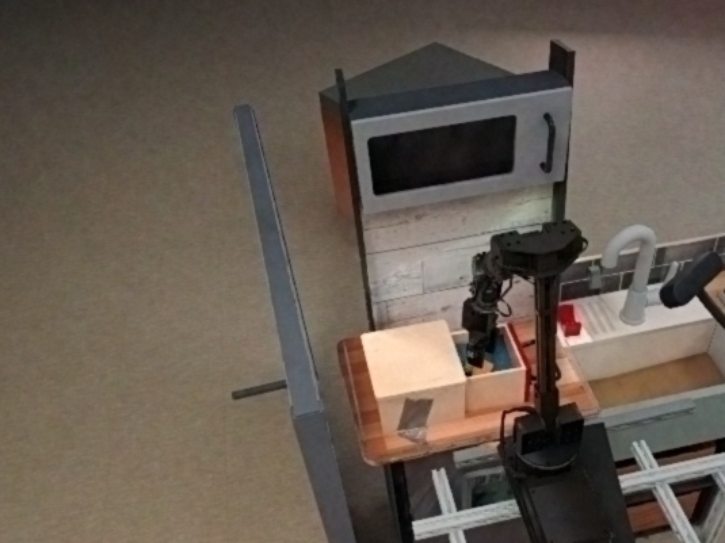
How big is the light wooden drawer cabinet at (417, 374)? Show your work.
Actual size: about 17.6 cm
Endpoints: (406, 326), (429, 424)
Apparent size = sqrt((429 - 406)^2 + (424 - 326)^2) = 101 px
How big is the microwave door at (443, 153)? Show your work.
Actual size: about 31.8 cm
Endpoints: (356, 167), (568, 134)
Apparent size = sqrt((568 - 356)^2 + (167 - 134)^2) = 215 px
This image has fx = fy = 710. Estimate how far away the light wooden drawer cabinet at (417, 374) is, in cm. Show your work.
Distance = focal length * actual size / apparent size = 710 * 17.6 / 101 = 123.7 cm
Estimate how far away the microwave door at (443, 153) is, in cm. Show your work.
Distance = focal length * actual size / apparent size = 710 * 31.8 / 215 = 105.0 cm
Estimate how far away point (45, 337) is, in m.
2.217
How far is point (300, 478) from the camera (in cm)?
180.2
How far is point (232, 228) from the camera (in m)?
2.569
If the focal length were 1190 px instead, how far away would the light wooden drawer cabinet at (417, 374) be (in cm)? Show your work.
Distance = focal length * actual size / apparent size = 1190 * 17.6 / 101 = 207.4 cm
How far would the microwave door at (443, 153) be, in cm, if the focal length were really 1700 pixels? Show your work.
Distance = focal length * actual size / apparent size = 1700 * 31.8 / 215 = 251.4 cm
